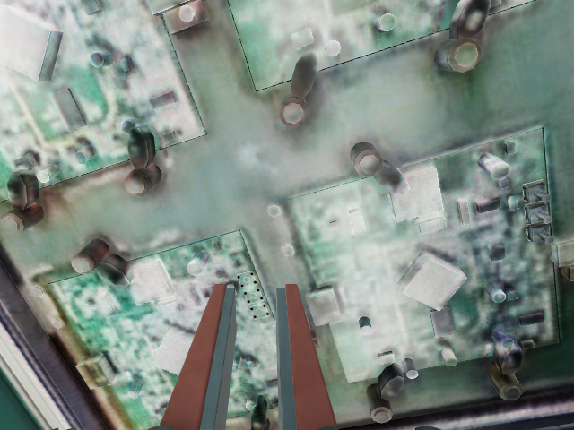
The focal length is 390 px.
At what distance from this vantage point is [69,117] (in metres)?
0.148

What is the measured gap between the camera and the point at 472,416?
194 mm

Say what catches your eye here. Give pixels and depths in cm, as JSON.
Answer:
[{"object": "green circuit board", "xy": [391, 306], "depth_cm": 17.7}]

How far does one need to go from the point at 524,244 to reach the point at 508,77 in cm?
6.7

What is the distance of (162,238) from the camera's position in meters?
0.168

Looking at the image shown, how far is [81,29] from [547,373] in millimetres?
244

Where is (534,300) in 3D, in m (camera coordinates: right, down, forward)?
(0.105, 0.037, 0.174)

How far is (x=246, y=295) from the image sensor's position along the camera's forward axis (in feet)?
0.581

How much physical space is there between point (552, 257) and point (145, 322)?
0.179 metres

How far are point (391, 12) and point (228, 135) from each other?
0.231ft

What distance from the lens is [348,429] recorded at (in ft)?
0.673

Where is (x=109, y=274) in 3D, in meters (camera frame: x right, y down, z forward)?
(-0.076, 0.026, 0.165)

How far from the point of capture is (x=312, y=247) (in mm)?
167

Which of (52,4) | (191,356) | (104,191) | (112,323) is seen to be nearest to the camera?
(191,356)

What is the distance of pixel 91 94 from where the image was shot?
146 millimetres

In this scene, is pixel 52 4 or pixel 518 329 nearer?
pixel 52 4

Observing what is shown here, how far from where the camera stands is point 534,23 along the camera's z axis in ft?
0.443

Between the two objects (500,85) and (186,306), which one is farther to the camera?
(186,306)
